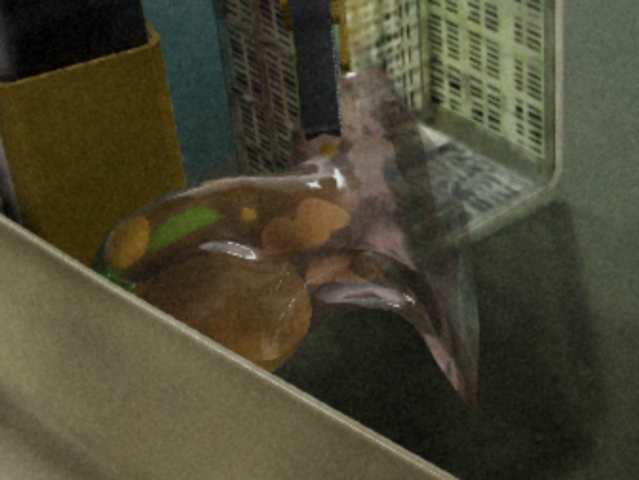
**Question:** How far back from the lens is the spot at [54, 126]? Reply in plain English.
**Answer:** That's 1.38 m.

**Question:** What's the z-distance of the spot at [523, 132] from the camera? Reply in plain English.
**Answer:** 2.48 m or so.

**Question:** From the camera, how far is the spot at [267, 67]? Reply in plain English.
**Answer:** About 2.25 m.

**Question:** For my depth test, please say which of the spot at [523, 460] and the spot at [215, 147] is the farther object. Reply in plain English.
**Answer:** It would be the spot at [215, 147].

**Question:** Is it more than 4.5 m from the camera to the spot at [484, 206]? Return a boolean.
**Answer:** False

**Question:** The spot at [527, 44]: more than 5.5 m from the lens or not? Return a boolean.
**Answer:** False

